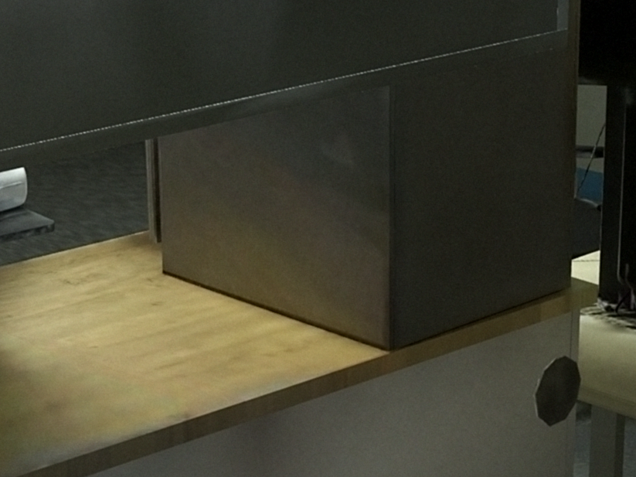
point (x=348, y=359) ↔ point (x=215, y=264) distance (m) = 0.3
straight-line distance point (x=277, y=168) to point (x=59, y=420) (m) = 0.5
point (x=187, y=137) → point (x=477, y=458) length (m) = 0.6
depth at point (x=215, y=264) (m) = 2.5
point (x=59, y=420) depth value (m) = 2.1
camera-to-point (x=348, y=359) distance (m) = 2.3
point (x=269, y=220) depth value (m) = 2.4
